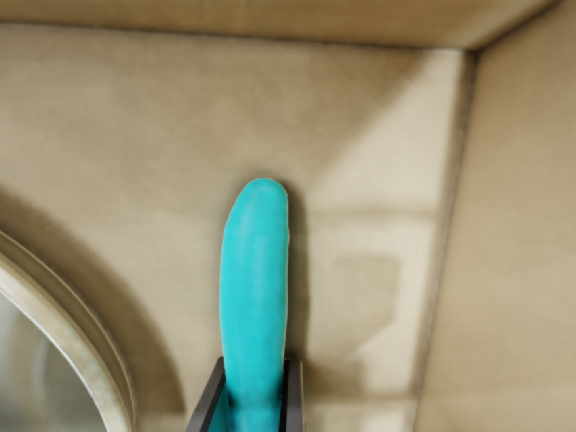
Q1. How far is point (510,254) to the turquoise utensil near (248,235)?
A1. about 6.8 centimeters

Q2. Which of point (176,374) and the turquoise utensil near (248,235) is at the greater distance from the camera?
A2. point (176,374)

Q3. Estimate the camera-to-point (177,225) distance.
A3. about 6.4 centimeters

